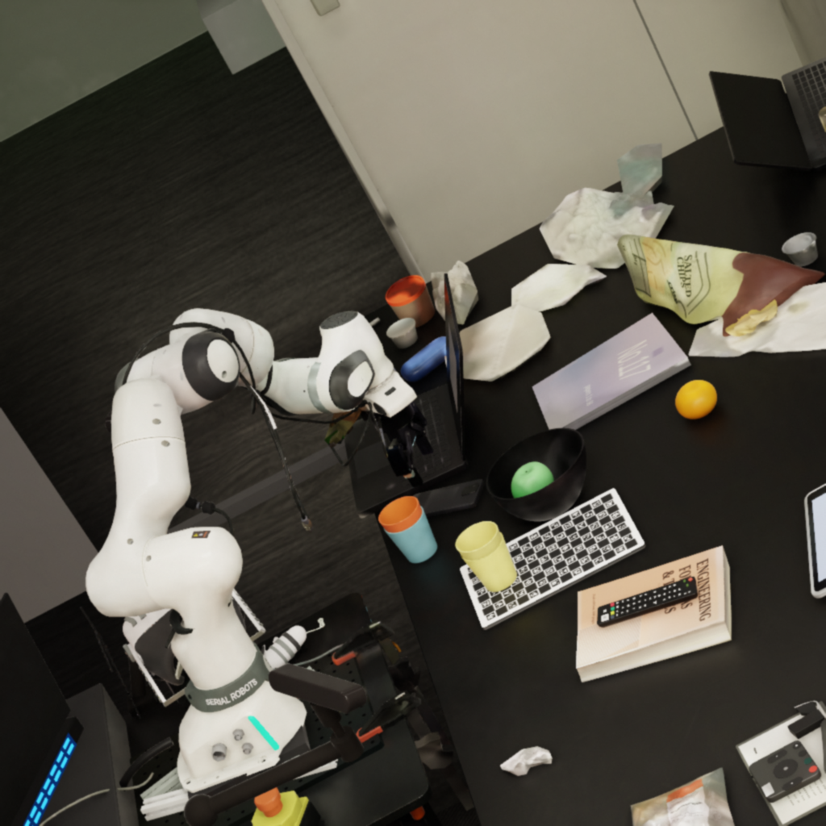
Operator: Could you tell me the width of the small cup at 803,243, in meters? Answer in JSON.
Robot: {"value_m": 0.06}
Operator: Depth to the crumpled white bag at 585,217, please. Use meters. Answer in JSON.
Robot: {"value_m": 4.56}
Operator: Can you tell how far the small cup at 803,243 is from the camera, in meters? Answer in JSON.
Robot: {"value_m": 4.12}
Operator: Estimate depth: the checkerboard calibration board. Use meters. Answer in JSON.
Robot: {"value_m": 3.66}
